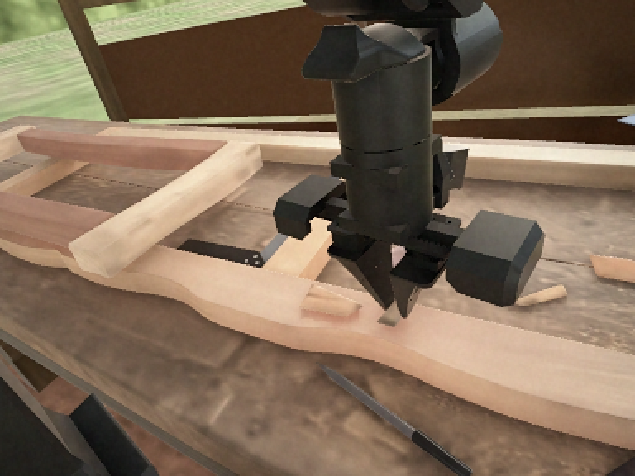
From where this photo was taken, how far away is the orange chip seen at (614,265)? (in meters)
Roughly 0.413 metres.

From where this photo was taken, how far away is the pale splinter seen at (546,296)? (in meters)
Roughly 0.395 metres.

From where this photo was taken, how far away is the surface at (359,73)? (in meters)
Roughly 0.206 metres.

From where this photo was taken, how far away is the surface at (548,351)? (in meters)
Roughly 0.313 metres.

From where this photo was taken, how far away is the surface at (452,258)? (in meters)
Roughly 0.254 metres.

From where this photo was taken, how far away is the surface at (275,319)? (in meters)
Roughly 0.381 metres.

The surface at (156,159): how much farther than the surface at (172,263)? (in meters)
Roughly 0.211 metres.

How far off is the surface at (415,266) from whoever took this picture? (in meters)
Roughly 0.292 metres.

